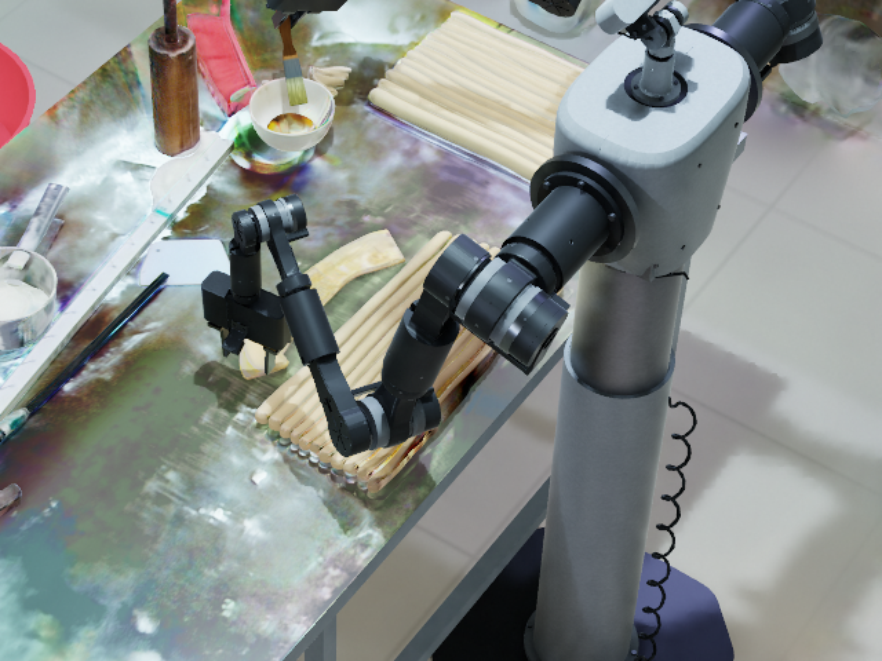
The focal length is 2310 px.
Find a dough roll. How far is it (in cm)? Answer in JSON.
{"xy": [492, 53], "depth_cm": 422.2}
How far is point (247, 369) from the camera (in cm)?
369.9
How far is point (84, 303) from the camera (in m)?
3.766
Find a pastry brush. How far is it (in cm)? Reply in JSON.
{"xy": [288, 61], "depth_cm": 401.7}
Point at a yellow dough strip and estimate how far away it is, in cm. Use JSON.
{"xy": [347, 256], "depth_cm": 388.1}
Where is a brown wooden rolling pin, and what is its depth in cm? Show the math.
Position in the image: (177, 73)
Edge pixels: (150, 80), (196, 76)
Apparent size = sqrt((196 - 150)**2 + (80 - 76)**2) = 46 px
True size ~ 7.9 cm
Depth = focal length * true size / apparent size = 2310 * 7.9 / 46 = 396.7 cm
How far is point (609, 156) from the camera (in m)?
3.195
